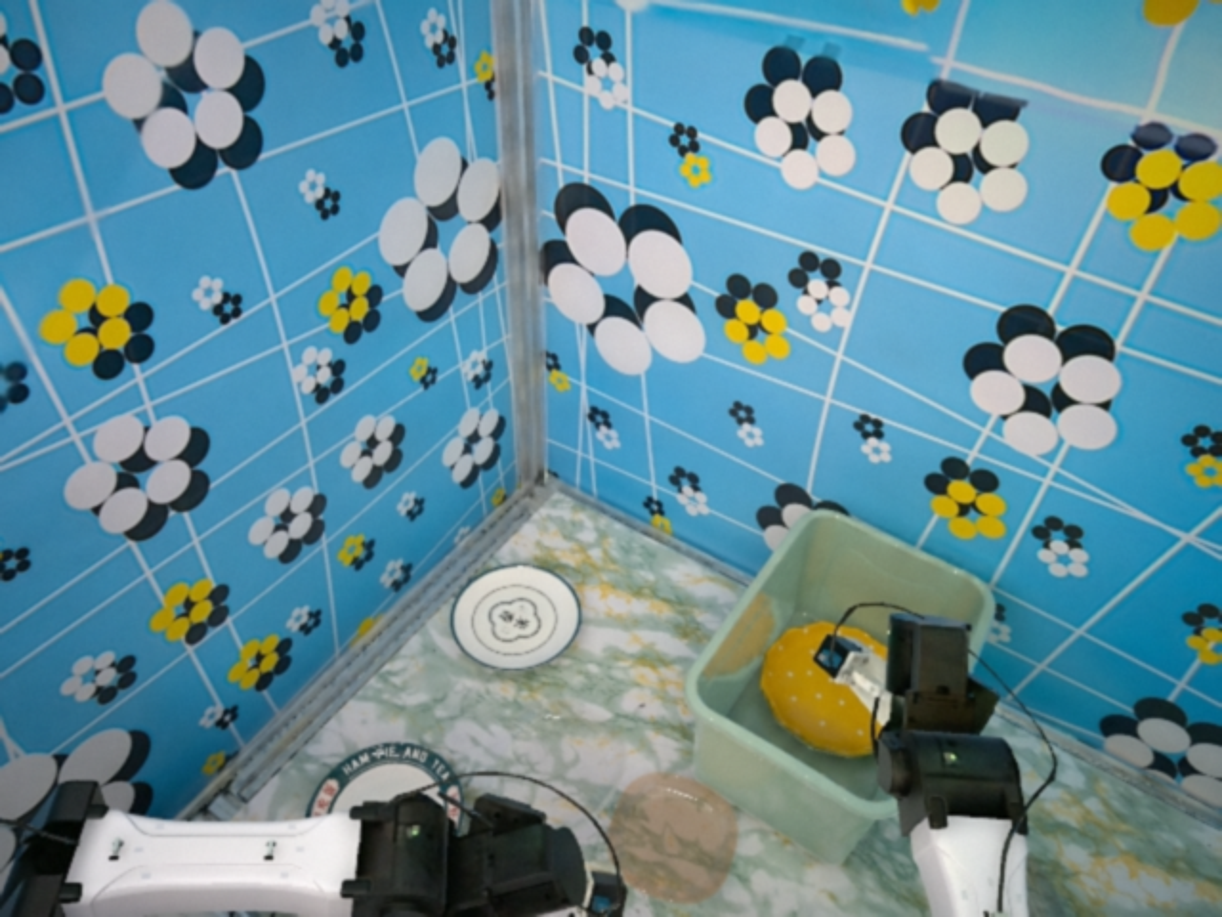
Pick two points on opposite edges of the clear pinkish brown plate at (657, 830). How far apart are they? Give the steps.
Actual span ≈ 14.4 cm
Edge pixels: (611, 817), (733, 858)
Apparent span = √((733 - 611)² + (858 - 817)²) = 129 px
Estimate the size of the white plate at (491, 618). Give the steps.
Actual span ≈ 18.2 cm
Edge pixels: (450, 618), (582, 618)
Apparent span = 582 - 450 = 132 px
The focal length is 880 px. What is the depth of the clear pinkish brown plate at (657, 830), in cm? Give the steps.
Distance from the camera = focal length · actual span / apparent span = 880 · 14.4 / 129 = 98.2 cm
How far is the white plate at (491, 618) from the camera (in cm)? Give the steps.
Distance from the camera = focal length · actual span / apparent span = 880 · 18.2 / 132 = 121.3 cm
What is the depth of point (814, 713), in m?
1.13
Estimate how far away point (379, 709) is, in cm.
113.5
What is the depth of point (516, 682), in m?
1.17
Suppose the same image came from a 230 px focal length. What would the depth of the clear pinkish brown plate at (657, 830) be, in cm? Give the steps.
Distance from the camera = focal length · actual span / apparent span = 230 · 14.4 / 129 = 25.7 cm
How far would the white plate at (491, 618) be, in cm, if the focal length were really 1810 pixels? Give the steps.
Distance from the camera = focal length · actual span / apparent span = 1810 · 18.2 / 132 = 249.6 cm
